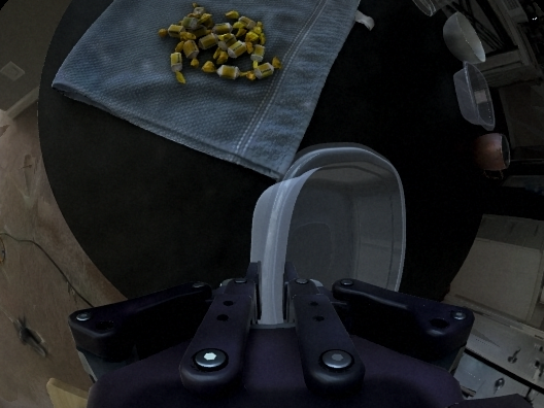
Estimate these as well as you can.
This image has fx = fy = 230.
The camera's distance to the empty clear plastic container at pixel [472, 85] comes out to 43 centimetres.
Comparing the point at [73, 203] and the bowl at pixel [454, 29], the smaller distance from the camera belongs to the point at [73, 203].
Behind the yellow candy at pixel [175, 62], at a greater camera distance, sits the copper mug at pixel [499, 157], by 13 centimetres.
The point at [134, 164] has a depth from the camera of 23 centimetres.
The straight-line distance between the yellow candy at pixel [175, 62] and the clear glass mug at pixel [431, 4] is 65 centimetres.
